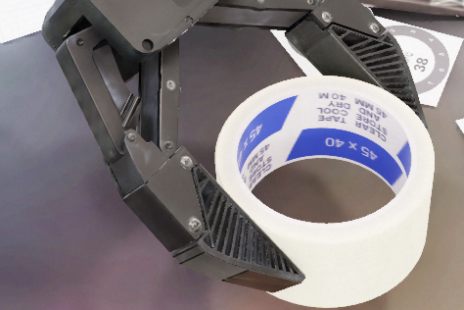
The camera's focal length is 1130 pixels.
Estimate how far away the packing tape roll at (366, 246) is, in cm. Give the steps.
Real span: about 10.0 cm
Edges: (287, 80), (384, 292)
Span in pixels = sqrt((384 - 287)^2 + (292 - 80)^2) = 233 px
Depth = focal length * real span / span in pixels = 1130 * 10.0 / 233 = 48.5 cm
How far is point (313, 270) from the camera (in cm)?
46.0
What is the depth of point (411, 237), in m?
0.47
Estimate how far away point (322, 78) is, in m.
0.51
